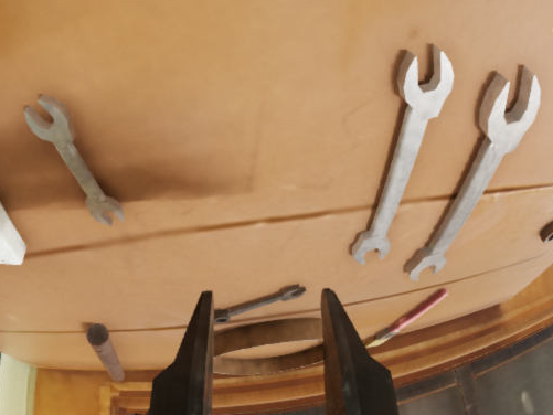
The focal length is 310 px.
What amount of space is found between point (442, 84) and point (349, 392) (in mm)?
103

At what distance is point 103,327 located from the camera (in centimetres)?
22.5

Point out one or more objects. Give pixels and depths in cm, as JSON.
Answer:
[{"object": "pink paint brush", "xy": [401, 323], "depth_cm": 33.3}, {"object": "brown ring", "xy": [315, 329], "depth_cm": 26.6}, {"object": "dark ring spanner", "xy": [552, 231], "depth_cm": 21.4}, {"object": "bright medium spanner", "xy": [406, 151], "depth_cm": 12.1}, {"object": "dark metal tube", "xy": [104, 348], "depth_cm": 22.4}]

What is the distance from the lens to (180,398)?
63mm

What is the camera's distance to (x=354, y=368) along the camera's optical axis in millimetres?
74

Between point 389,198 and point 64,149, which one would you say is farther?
point 389,198

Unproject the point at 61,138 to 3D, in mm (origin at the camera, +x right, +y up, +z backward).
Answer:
(-72, 25, -87)

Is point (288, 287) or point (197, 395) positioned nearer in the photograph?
point (197, 395)

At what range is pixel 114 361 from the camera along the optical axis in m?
0.27

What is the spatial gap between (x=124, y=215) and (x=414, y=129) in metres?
0.13

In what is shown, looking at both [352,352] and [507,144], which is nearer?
[352,352]

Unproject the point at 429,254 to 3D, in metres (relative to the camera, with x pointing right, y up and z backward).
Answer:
(0.107, -0.030, -0.197)

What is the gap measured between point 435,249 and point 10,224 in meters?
0.25

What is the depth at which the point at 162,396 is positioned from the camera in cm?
6.3

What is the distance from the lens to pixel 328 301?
0.10m

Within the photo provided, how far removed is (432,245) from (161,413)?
18.8 cm

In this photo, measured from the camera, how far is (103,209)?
0.12 m

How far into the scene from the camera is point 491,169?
135 mm
